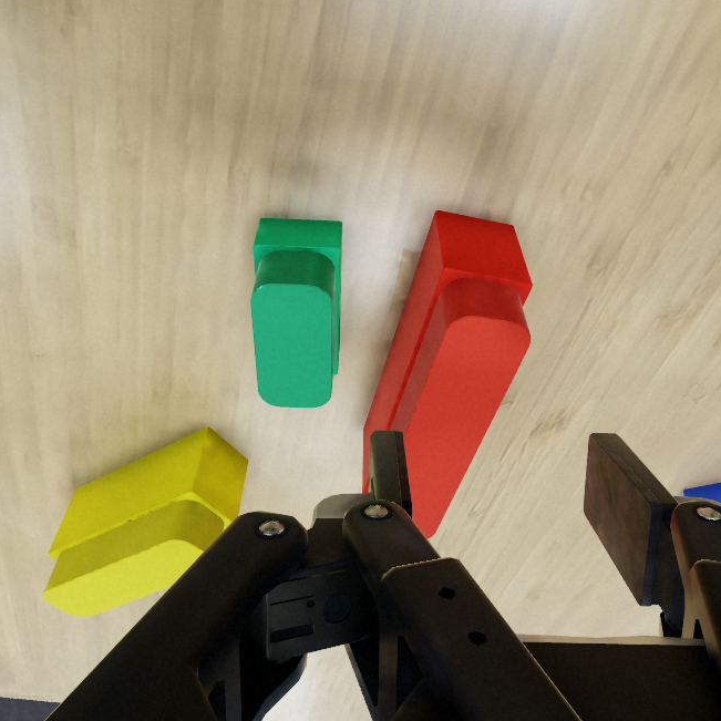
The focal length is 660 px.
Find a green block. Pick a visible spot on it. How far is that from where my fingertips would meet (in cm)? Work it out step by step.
Where the fingertips would meet: pixel (493, 468), depth ~ 16.5 cm
Green block: pixel (292, 291), depth ~ 22.0 cm
Ahead = object depth - fingertip depth = 22.0 - 16.5 = 5.5 cm
Right of the fingertips ~ -5.7 cm
Down from the fingertips ~ -4.5 cm
Straight-line distance = sqrt(ahead**2 + right**2 + down**2) = sqrt(5.5**2 + (-5.7)**2 + (-4.5)**2) = 9.1 cm
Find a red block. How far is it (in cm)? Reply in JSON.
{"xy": [438, 361], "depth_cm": 21.3}
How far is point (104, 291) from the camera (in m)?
0.27
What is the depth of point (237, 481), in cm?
32.0
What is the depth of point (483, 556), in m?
0.39
